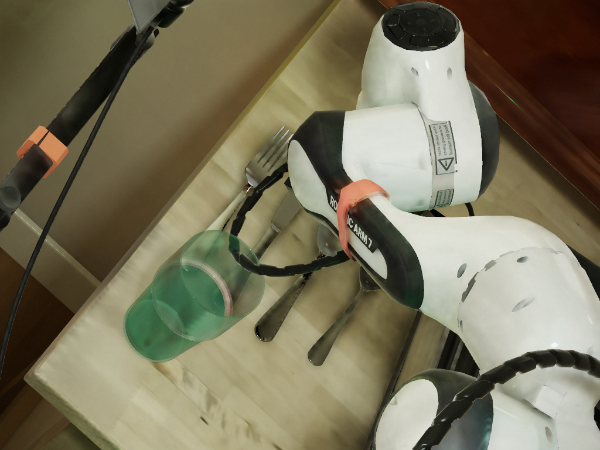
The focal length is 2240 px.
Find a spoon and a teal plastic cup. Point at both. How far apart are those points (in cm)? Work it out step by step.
Spoon: pixel (273, 322), depth: about 218.5 cm
Teal plastic cup: pixel (184, 310), depth: about 199.6 cm
Difference in the image plane: about 7.9 cm
Depth difference = 218.5 - 199.6 = 18.9 cm
Distance = sqrt(difference in the image plane^2 + depth difference^2) = sqrt(7.9^2 + 18.9^2) = 20.5 cm
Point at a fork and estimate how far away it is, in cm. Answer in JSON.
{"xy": [254, 170], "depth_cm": 225.3}
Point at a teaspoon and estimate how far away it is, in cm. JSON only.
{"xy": [316, 354], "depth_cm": 219.6}
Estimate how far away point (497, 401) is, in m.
1.632
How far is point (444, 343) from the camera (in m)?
2.128
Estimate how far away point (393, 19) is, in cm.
196.1
